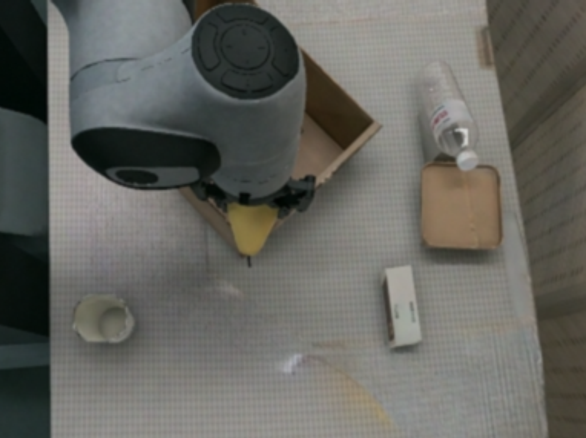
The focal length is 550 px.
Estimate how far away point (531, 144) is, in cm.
137.0
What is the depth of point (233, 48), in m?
0.353
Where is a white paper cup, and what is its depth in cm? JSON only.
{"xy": [109, 313], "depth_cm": 81.6}
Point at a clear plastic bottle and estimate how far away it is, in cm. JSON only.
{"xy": [459, 129], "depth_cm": 77.5}
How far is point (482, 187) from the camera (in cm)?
82.6
